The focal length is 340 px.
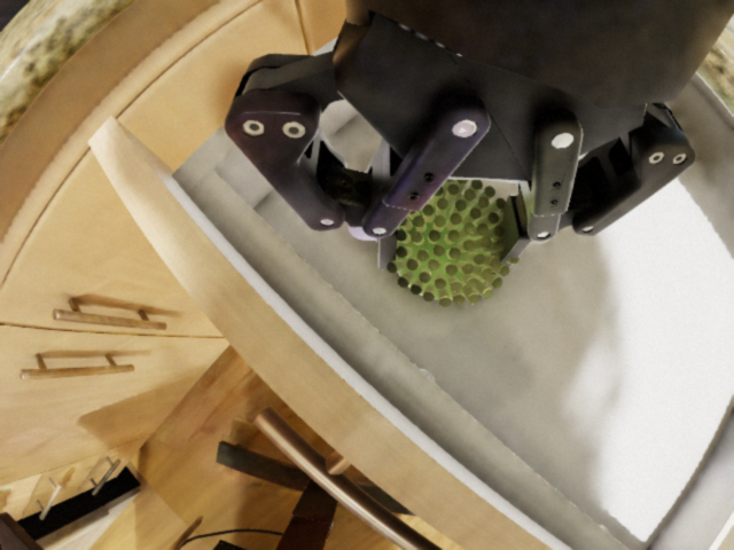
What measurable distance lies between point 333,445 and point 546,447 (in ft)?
0.47

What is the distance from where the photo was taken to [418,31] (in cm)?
4.0

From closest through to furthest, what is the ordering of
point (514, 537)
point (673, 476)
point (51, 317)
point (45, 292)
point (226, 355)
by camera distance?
point (514, 537), point (673, 476), point (45, 292), point (51, 317), point (226, 355)

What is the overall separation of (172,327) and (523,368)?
519 mm

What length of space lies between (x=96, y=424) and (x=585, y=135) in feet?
2.47

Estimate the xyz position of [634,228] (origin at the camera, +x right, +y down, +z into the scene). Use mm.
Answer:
(181, -31, 179)

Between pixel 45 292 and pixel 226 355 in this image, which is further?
pixel 226 355

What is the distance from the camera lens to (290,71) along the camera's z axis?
2.84 inches

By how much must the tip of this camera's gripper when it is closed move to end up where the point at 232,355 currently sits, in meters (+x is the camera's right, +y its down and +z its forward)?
(-0.415, 0.236, 0.715)

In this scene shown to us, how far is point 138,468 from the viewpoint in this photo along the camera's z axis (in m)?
0.82

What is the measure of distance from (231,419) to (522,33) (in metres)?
1.01

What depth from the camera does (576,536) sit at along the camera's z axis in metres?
0.10

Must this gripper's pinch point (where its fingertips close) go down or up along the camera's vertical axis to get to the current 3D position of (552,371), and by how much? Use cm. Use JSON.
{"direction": "down", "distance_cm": 6.4}

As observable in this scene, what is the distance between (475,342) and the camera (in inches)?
6.70

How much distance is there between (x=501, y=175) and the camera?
0.09 m

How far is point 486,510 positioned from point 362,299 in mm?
118

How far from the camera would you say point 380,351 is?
120 millimetres

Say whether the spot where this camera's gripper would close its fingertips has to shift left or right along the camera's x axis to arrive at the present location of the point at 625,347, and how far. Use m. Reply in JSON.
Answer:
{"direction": "right", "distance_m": 0.123}

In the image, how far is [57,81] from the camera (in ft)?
0.41

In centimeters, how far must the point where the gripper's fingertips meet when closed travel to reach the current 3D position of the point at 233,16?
24.3

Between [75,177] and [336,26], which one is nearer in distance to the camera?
[75,177]

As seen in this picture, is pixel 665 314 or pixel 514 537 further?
pixel 665 314

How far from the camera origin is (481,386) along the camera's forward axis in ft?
0.54

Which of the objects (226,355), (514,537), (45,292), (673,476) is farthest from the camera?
(226,355)

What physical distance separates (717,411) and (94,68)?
1.708ft

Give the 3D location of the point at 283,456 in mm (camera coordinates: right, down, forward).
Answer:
(-230, 502, 831)

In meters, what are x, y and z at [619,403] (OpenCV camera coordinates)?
(0.157, 0.080, 0.160)
